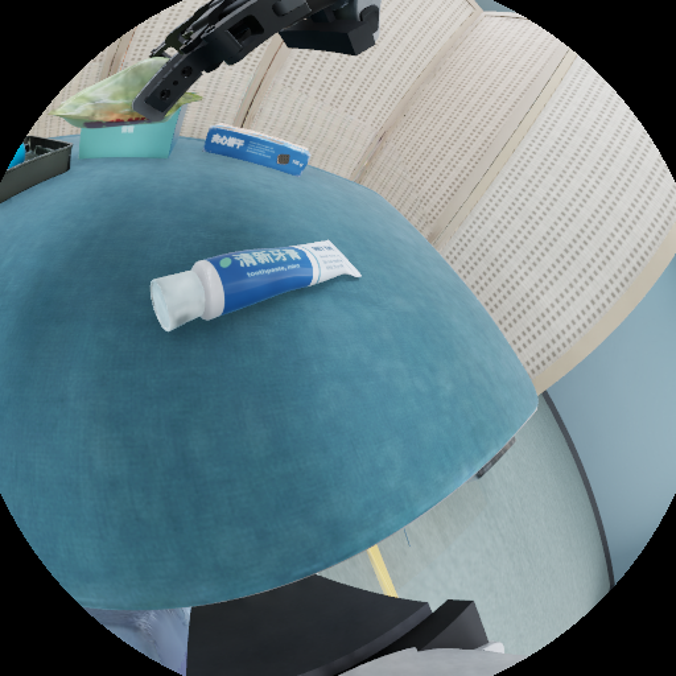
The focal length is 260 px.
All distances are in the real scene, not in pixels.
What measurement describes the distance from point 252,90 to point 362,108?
392 millimetres

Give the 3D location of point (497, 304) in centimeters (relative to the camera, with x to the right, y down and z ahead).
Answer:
(38.3, -8.1, 53.1)

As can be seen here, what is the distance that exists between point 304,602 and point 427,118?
113.9 centimetres

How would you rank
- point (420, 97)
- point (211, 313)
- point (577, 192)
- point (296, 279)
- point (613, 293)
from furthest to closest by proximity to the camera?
point (420, 97), point (577, 192), point (613, 293), point (296, 279), point (211, 313)

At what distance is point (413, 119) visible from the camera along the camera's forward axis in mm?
658

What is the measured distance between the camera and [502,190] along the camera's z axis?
481mm

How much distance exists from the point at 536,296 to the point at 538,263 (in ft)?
0.25

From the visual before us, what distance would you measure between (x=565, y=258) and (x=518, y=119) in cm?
40.8

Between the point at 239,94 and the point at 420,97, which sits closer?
the point at 239,94

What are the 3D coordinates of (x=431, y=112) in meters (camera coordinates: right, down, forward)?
(0.320, -0.774, 0.597)

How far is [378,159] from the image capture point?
0.82 m

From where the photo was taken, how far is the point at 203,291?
123mm

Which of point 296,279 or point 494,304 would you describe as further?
point 494,304

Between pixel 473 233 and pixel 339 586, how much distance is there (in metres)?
0.74

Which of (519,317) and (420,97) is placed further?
(420,97)

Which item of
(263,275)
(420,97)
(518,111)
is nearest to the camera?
(263,275)

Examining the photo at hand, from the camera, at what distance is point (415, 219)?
28.54 inches

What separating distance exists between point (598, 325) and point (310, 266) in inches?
21.79

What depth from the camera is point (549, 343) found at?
0.42 metres

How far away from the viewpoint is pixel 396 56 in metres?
0.48

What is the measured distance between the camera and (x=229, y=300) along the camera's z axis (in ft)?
0.44

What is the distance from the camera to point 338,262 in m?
0.24

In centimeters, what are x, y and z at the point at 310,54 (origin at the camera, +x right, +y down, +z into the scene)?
(-8.3, -86.9, 43.2)
